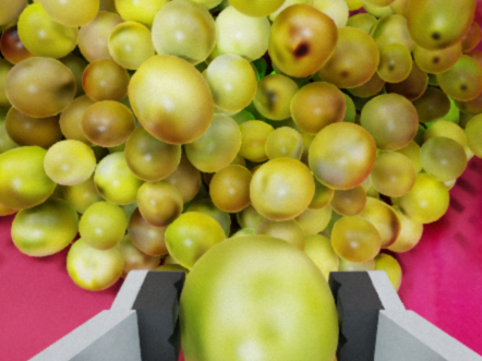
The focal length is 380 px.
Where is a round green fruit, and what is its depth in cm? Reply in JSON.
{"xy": [252, 312], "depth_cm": 7.8}
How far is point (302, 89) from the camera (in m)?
0.261
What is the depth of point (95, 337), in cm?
7.8
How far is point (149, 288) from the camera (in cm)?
9.4
